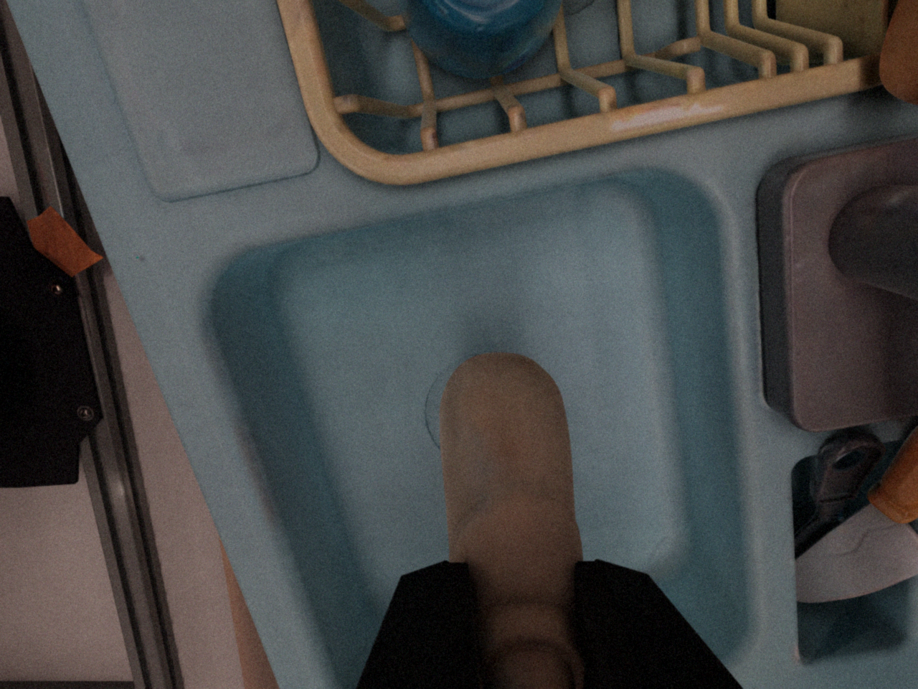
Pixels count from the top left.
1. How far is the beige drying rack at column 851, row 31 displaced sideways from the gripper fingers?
right 3.9 in
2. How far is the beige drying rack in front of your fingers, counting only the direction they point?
3.9 in
